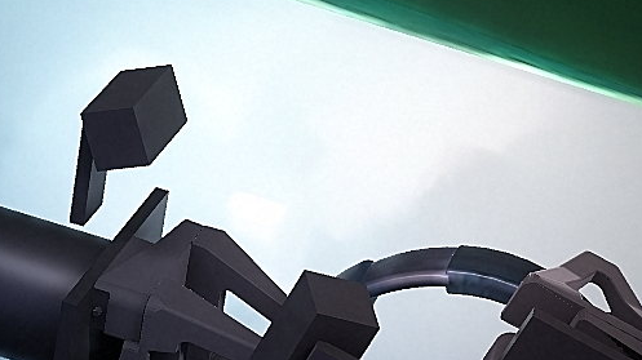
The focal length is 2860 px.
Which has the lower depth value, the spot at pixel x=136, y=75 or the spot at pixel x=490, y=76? The spot at pixel x=136, y=75.
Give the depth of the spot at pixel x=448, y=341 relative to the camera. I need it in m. 1.34 meters.
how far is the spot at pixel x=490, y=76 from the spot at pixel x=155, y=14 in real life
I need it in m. 0.17 meters.
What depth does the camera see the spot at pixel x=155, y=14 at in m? 1.43 meters.
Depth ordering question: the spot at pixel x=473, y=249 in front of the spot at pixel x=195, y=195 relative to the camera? Yes.
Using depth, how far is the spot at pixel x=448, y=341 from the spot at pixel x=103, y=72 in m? 0.22 meters.
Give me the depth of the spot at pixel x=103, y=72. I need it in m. 1.42 meters.
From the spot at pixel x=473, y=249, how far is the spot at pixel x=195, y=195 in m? 0.33 meters.
